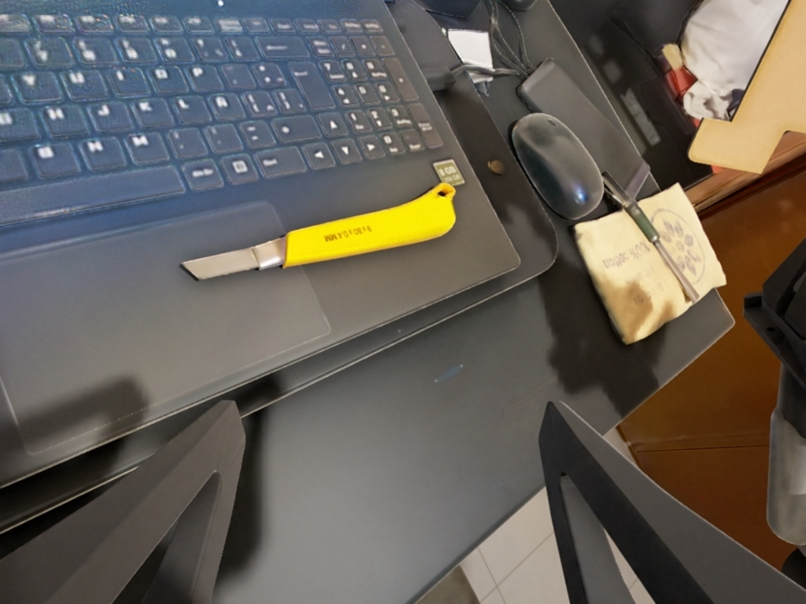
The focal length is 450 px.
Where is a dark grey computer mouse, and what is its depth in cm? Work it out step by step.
Position in the image: (578, 179)
Edge pixels: (525, 115), (590, 211)
Size in pixels = sqrt((590 - 525)^2 + (211 - 115)^2) = 116 px
True size: about 9.8 cm
Distance from the camera = focal length * true size / size in pixels = 450 * 9.8 / 116 = 38.0 cm
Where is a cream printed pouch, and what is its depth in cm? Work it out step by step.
Position in the image: (621, 251)
Edge pixels: (590, 221), (659, 327)
Size in pixels = sqrt((659 - 590)^2 + (327 - 221)^2) = 126 px
True size: about 10.9 cm
Distance from the camera = focal length * true size / size in pixels = 450 * 10.9 / 126 = 38.9 cm
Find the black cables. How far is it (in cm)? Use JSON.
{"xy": [494, 13], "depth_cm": 43.3}
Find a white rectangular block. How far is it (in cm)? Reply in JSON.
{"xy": [461, 39], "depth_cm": 37.2}
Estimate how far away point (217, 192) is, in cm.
22.3
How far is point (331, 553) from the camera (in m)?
0.223
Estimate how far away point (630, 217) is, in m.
0.405
